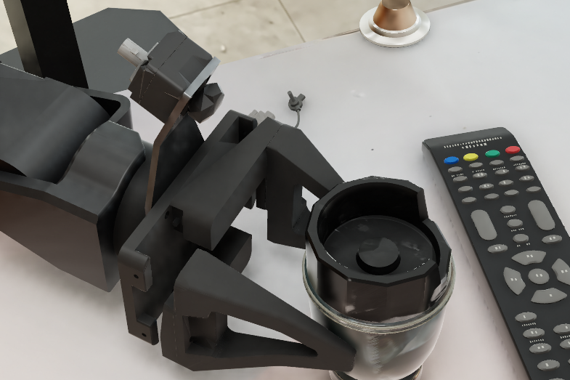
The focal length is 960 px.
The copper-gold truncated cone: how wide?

1.4 inches

